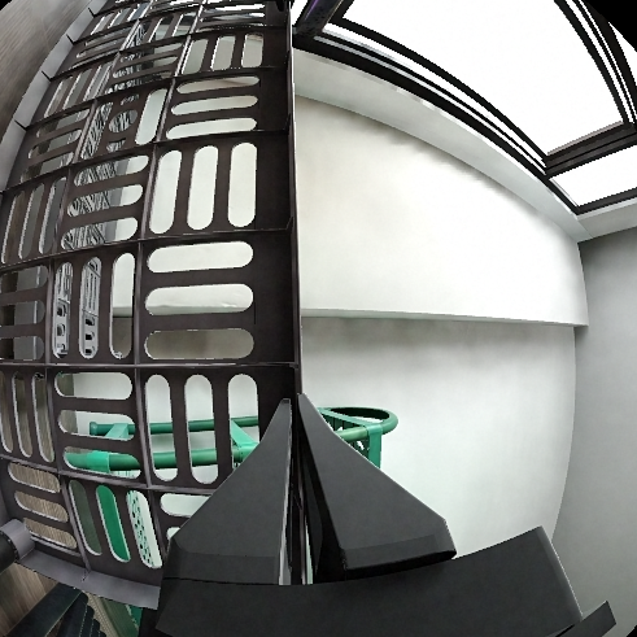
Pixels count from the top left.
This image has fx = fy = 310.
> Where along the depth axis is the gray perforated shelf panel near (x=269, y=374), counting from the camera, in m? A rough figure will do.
0.12m
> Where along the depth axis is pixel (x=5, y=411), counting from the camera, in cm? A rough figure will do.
15cm
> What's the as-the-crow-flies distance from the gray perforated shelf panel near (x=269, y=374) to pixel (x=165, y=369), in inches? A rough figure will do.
2in
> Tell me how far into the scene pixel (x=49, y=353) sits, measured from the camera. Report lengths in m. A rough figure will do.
0.11m
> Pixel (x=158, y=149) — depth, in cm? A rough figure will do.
13cm
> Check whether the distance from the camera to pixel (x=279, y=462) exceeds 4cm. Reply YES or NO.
YES
